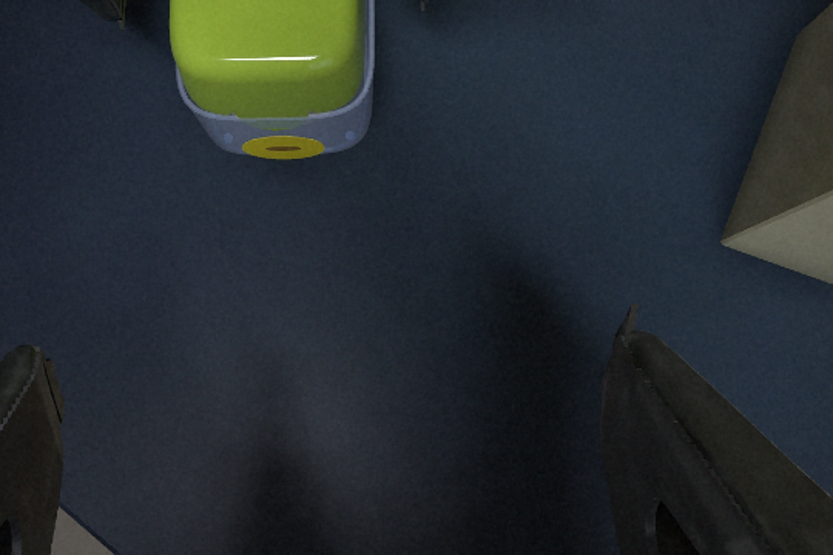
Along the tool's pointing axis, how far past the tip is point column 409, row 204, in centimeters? 11.0 centimeters
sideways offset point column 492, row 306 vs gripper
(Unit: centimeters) Right 3.9 centimeters
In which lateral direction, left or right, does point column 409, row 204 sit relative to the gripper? Right
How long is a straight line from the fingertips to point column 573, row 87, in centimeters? 15.4 centimeters
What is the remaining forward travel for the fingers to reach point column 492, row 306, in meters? 0.088 meters
